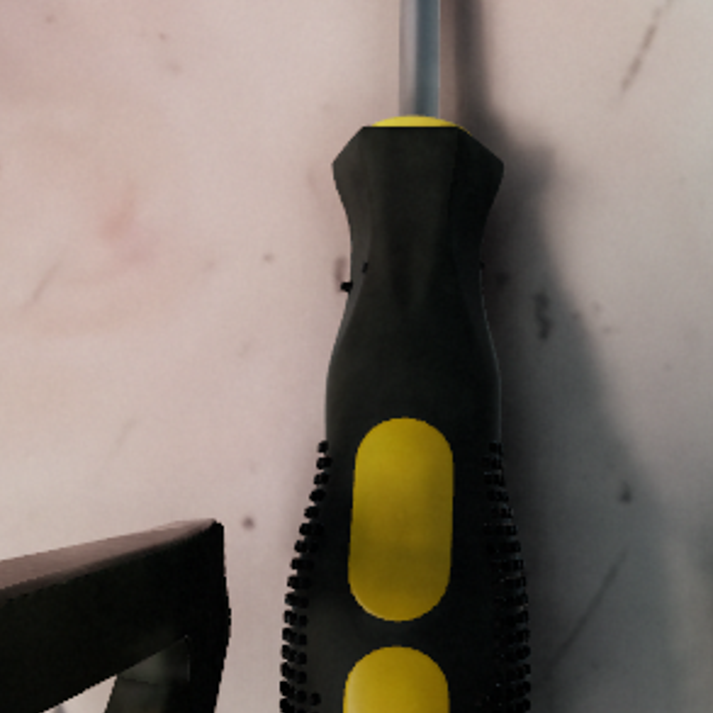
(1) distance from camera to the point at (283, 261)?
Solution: The camera is 10.4 cm from the point at (283, 261).
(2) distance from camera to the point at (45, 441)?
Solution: The camera is 10.6 cm from the point at (45, 441).
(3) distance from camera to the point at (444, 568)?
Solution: The camera is 7.2 cm from the point at (444, 568).
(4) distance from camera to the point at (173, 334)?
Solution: The camera is 10.5 cm from the point at (173, 334).
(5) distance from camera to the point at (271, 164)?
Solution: The camera is 10.6 cm from the point at (271, 164).
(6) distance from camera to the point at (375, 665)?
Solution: The camera is 7.0 cm from the point at (375, 665).
